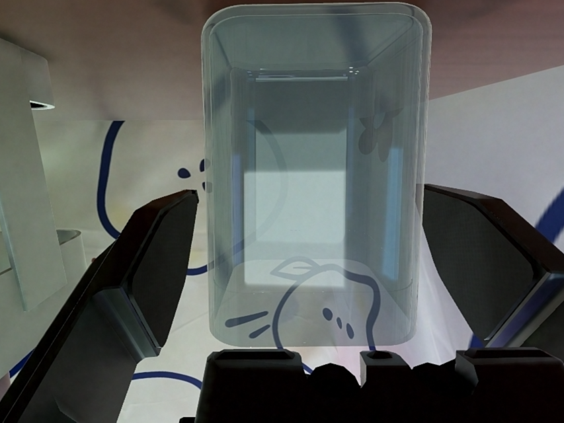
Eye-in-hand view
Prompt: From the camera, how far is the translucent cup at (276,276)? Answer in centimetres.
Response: roughly 8.7 centimetres

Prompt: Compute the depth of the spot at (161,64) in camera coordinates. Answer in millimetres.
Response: roughly 131 millimetres

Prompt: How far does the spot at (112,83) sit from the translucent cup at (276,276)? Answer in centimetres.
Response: roughly 15.9 centimetres

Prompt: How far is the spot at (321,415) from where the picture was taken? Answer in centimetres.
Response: roughly 2.4 centimetres

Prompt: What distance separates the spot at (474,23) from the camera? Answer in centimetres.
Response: roughly 9.4 centimetres

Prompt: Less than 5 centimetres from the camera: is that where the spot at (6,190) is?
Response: nope

